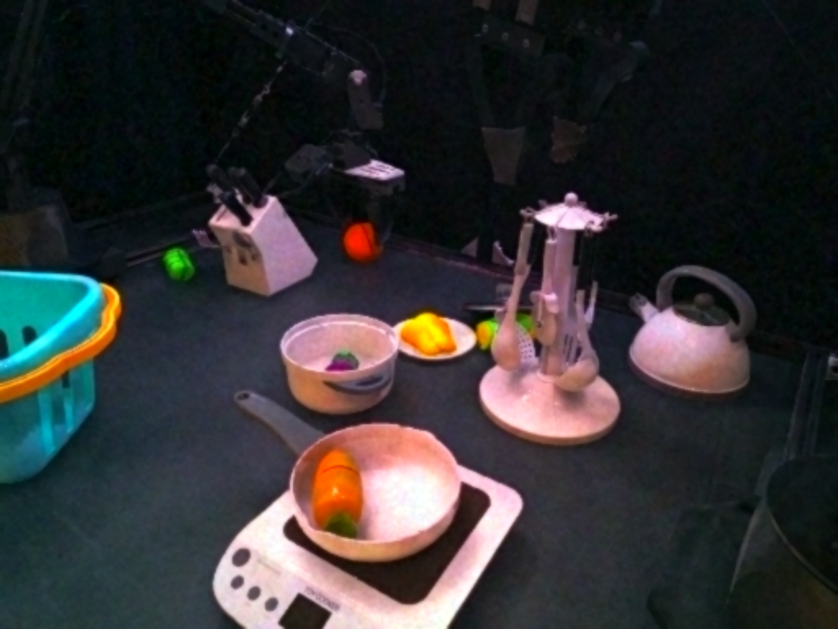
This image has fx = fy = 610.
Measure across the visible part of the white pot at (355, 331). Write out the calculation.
Real span ~ 10.3 cm
Edge pixels: (284, 364), (394, 364)
Span in pixels = 394 - 284 = 110 px
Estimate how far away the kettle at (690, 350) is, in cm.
63.3
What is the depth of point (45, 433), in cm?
54.9
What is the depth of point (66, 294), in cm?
55.9
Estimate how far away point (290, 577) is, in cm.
38.7
